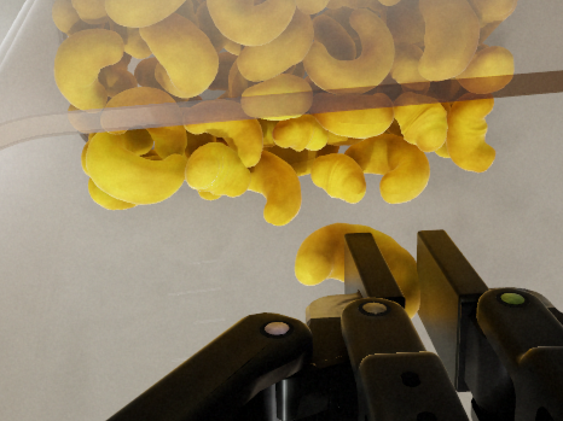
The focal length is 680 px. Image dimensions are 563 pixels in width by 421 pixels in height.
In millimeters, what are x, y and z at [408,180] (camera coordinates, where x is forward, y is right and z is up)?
(227, 43, 10)

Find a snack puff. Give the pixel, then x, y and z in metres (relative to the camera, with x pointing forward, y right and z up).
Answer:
(342, 173), at (0.231, 0.021, 0.013)

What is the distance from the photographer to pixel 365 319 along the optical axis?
12.0 centimetres

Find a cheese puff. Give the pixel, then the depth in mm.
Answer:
[114,155], 207 mm

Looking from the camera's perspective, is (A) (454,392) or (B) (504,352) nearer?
(A) (454,392)

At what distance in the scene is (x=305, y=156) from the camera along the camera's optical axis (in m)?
0.238

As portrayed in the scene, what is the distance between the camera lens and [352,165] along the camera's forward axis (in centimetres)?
23.1

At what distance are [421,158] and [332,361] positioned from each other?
0.129 m

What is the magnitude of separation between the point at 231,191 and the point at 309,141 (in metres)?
0.031

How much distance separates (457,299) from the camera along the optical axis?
134 mm

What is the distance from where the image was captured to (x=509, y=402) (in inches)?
4.95

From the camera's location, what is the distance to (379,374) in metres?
0.095

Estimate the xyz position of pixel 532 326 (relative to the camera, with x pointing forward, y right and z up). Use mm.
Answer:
(115, 42, -19)

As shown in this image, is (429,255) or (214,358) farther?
(429,255)

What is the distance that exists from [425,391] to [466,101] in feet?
0.518

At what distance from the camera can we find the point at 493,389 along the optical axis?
0.415 ft

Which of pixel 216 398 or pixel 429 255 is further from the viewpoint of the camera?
pixel 429 255

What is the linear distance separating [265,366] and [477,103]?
0.150 metres

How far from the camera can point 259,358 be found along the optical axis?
0.109 meters
